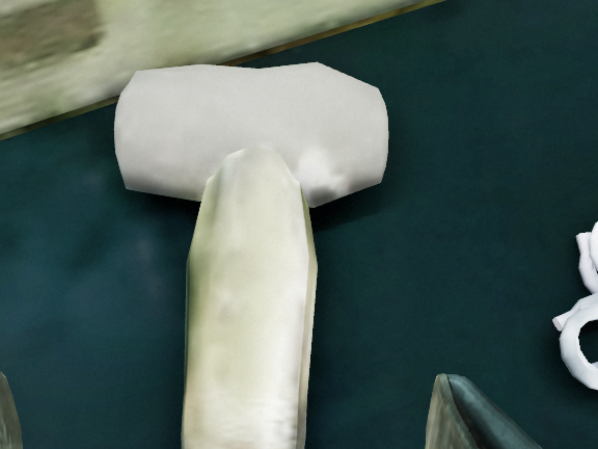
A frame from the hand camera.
Question: Give me the range from the camera to pixel x=207, y=265. Give it in cm. Number only.
Answer: 14.1

Question: The hammer @ x=261, y=333: less than 30 centimeters from camera? Yes or no?
Answer: yes

Question: Along the viewing direction, how far away is pixel x=300, y=447? Give it in cm. Number only.
Answer: 13.8

Question: From this vantage point, how far off is pixel x=278, y=180? Give it in cm. Number only.
Answer: 14.6

Question: Calculate the distance from pixel x=230, y=180 to the hammer @ x=261, y=333. Give it in cm. Number only.
Answer: 3.3

Question: Please report the distance between the lens and pixel x=230, y=180. Give it in cm. Number only.
Answer: 14.6

